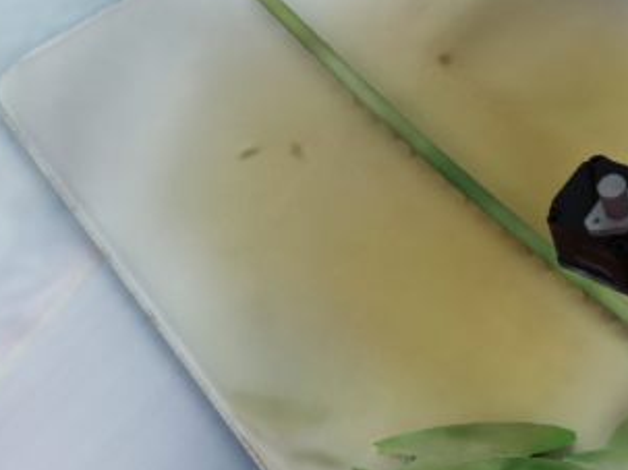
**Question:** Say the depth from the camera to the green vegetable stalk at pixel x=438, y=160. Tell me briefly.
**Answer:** Close to 42.6 inches.

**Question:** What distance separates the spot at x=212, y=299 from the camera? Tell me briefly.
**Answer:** That's 42.1 inches.

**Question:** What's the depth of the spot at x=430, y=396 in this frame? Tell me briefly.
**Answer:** It's about 41.4 inches away.

